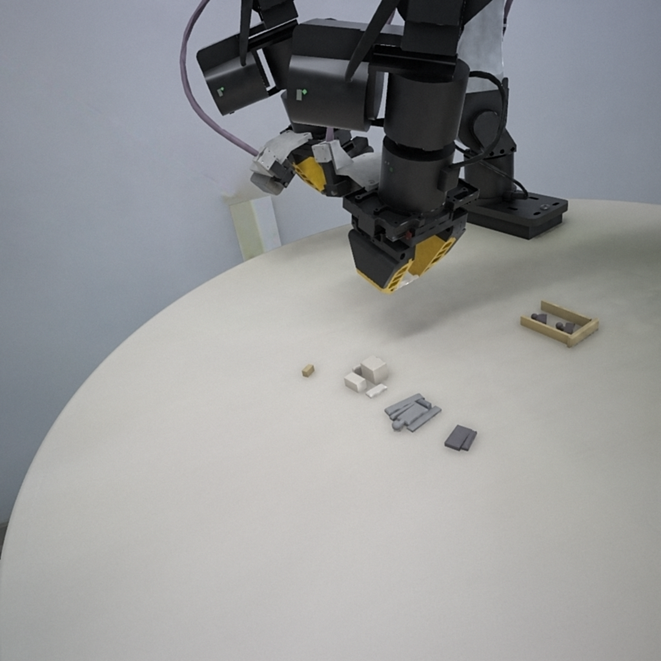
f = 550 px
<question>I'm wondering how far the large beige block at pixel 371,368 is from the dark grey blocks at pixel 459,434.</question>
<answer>102 millimeters</answer>
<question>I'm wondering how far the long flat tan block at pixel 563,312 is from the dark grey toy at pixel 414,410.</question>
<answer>188 millimeters</answer>
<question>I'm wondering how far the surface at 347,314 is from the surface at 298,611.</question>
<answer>332 millimeters</answer>
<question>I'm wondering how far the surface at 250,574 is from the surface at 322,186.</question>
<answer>522 millimeters</answer>
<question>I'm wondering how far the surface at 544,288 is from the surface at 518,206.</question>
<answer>161 millimeters</answer>
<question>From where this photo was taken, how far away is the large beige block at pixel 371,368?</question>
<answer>480 millimeters</answer>
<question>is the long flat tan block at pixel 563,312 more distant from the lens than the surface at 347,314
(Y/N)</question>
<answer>N</answer>
